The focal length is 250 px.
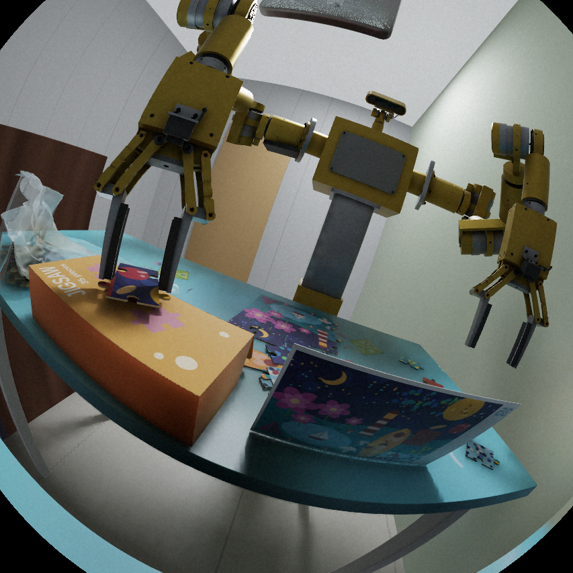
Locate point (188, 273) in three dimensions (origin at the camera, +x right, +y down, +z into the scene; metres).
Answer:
(-0.223, -0.028, 0.544)

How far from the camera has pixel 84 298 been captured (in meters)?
0.164

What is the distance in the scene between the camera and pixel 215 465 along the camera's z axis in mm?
144

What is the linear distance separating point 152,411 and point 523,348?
441mm

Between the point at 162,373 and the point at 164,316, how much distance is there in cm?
7.8

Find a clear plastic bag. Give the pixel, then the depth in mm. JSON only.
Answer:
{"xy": [33, 244], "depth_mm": 211}

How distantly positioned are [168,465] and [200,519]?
24.1cm

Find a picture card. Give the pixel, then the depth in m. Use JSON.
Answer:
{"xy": [372, 424], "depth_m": 0.145}

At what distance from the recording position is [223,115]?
20.4cm

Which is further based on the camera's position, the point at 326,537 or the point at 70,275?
the point at 326,537

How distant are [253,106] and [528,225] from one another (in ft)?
2.635

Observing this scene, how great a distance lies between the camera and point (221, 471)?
144 mm

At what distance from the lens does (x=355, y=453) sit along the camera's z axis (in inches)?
7.05

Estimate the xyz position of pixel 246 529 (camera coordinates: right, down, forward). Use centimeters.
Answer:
(-13.6, 80.4, 55.5)

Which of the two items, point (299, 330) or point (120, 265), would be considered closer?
point (120, 265)

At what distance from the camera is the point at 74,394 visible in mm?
748

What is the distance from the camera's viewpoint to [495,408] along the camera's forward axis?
0.118m

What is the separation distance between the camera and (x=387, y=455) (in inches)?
6.89

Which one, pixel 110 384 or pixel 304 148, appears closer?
pixel 110 384
